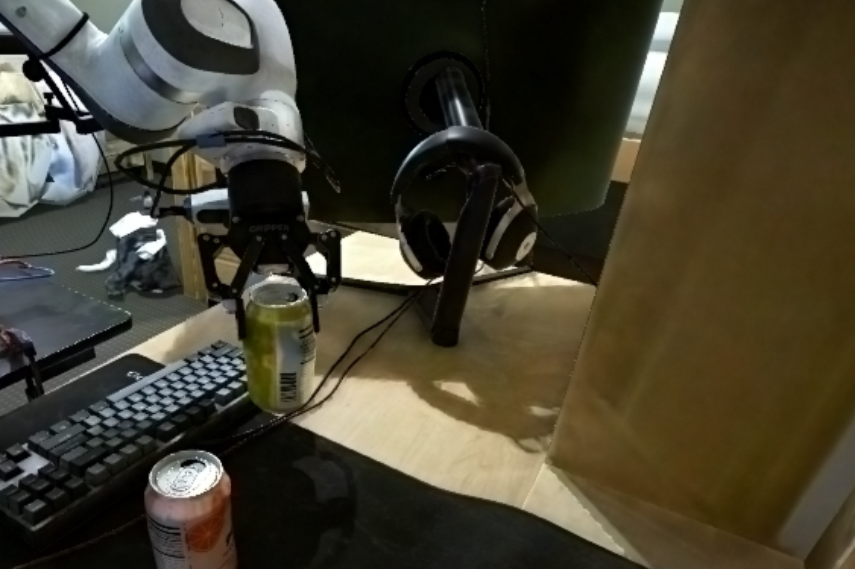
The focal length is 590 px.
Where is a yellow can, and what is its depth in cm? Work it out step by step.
Pixel: (266, 342)
Endpoints: (278, 284), (278, 414)
Size in the image = 414 - 284 = 130 px
Physical size: about 13.0 cm
Distance = focal length * physical size / size in the image = 590 * 13.0 / 130 = 59.0 cm
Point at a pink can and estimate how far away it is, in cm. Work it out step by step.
Pixel: (193, 512)
Endpoints: (148, 529), (232, 521)
Size in the image = sqrt((232 - 148)^2 + (529 - 521)^2) = 84 px
Physical size: about 6.4 cm
Distance = focal length * physical size / size in the image = 590 * 6.4 / 84 = 45.0 cm
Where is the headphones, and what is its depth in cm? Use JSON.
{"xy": [425, 235], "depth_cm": 80.6}
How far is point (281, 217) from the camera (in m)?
0.586
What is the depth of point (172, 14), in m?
0.499
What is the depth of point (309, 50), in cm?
84.4
